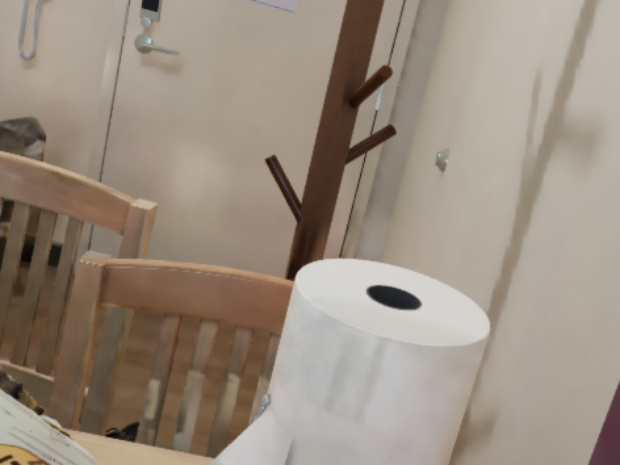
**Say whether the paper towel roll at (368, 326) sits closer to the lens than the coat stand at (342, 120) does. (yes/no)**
yes

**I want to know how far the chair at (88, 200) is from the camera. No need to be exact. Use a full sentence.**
The chair at (88, 200) has a depth from the camera of 126cm.

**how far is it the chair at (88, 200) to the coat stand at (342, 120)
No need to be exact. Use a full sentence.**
The distance of the chair at (88, 200) from the coat stand at (342, 120) is about 41cm.

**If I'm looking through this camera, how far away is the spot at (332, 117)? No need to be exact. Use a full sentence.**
From where the picture was taken, the spot at (332, 117) is about 125cm away.

